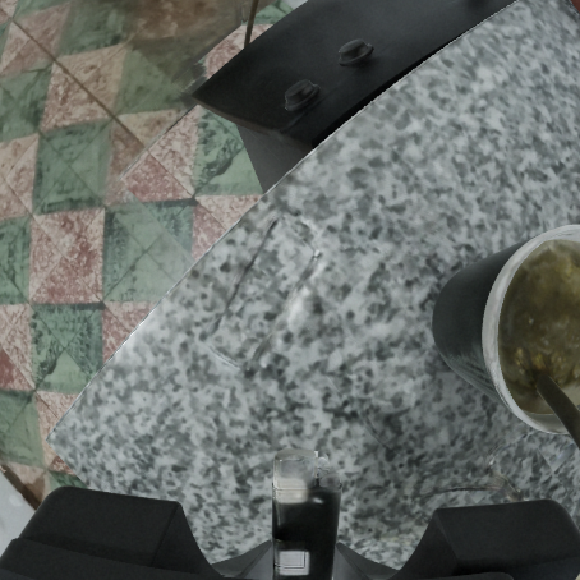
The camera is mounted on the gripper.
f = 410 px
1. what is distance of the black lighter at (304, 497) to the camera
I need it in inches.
approx. 5.0 inches
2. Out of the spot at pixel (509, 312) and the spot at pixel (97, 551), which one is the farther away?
the spot at pixel (509, 312)
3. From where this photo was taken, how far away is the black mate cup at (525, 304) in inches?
approx. 5.1 inches
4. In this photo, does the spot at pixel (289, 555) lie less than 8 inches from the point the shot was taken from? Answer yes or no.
yes
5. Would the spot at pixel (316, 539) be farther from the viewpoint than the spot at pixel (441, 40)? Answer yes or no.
no
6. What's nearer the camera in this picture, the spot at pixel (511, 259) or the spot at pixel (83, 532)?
the spot at pixel (83, 532)
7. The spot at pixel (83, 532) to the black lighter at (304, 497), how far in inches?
approx. 4.1 inches
